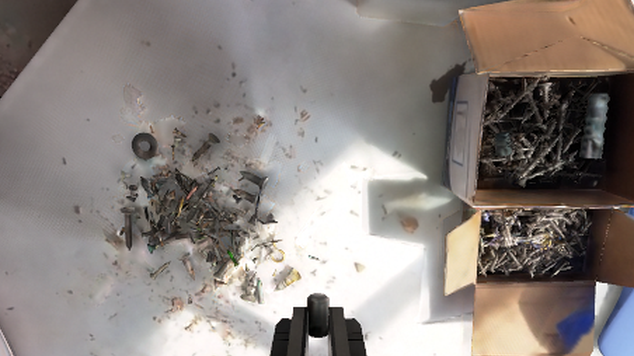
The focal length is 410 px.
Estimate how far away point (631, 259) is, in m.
0.26
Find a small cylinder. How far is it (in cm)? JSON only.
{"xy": [316, 307], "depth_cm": 17.6}
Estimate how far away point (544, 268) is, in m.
0.29
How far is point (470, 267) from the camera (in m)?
0.28
